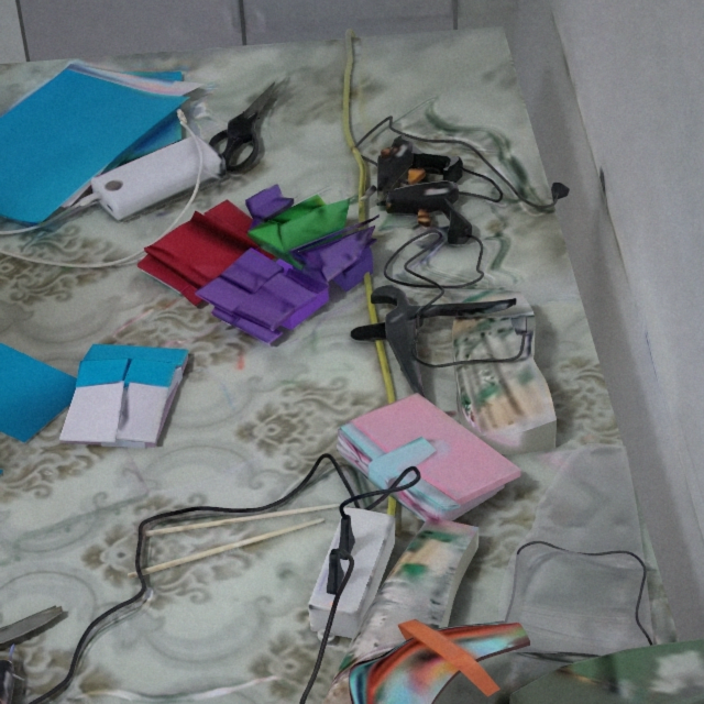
Operator: the colorful swirled wedge at 428,663 further than 0.9 m from cam
(Y/N)
Robot: Y
Operator: Would you say the point at 342,549 is behind the point at 166,83, depth-wise, from the camera's view? (Y/N)
Robot: N
Operator: Give me the range from the camera to the point at 41,217. (in m)
Robot: roughly 2.12 m
Operator: Estimate the distance from the camera to the point at 393,586. (in m)
Robot: roughly 1.64 m
Operator: How far from the camera would you say the point at 150,375 is (m)?
Robot: roughly 1.90 m
